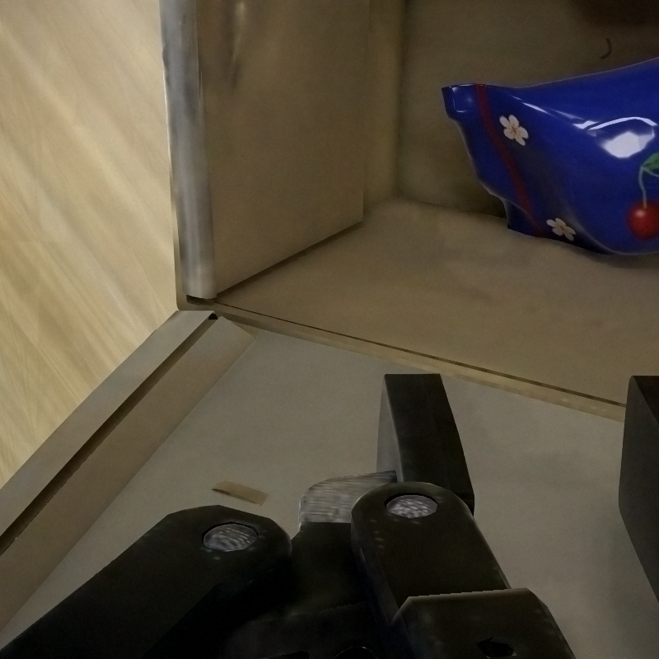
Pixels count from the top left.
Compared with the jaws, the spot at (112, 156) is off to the left.
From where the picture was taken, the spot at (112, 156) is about forty-four centimetres away.
